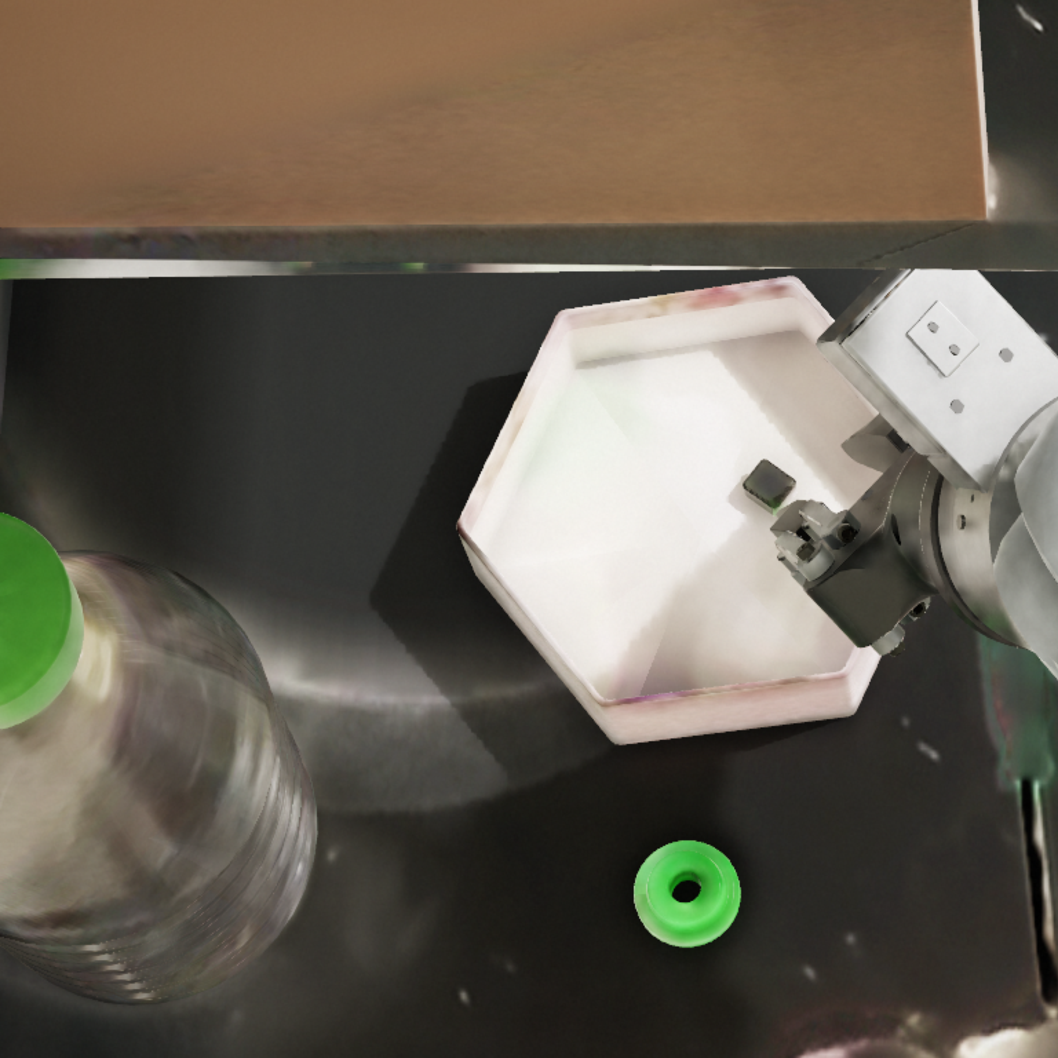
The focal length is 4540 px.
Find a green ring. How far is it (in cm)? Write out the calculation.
Location: (718, 874)
Edges: (650, 856), (724, 931)
Size in the image = √((724 − 650)² + (931 − 856)²) = 105 px
Real size ≈ 3.3 cm
Depth = focal length × real size ÷ size in the image = 4540 × 3.3 ÷ 105 = 142.7 cm
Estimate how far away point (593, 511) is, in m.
1.445
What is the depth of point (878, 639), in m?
1.286
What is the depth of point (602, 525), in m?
1.444
